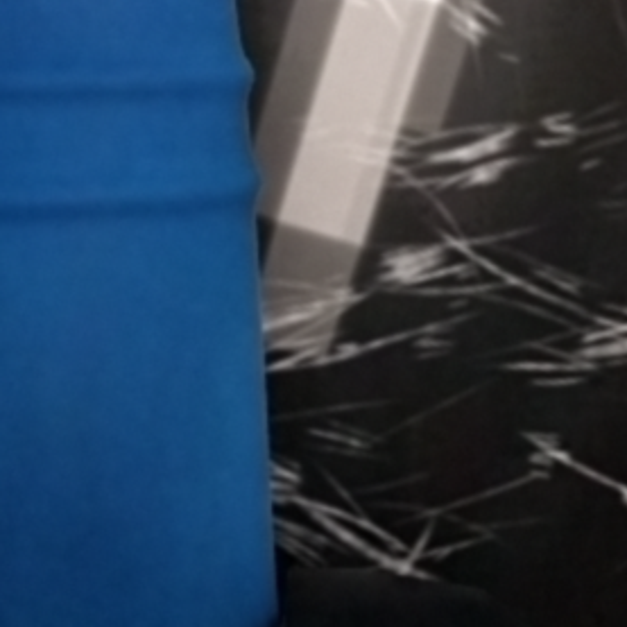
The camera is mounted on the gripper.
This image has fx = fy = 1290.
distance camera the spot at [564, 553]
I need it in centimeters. around 9.7 centimeters
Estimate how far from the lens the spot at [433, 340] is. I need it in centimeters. around 9.4 centimeters
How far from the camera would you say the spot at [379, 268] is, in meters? around 0.092 meters
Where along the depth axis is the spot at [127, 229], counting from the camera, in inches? around 2.1 inches
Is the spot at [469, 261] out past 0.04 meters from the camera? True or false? true
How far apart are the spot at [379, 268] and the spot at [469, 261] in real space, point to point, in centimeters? around 0.6 centimeters
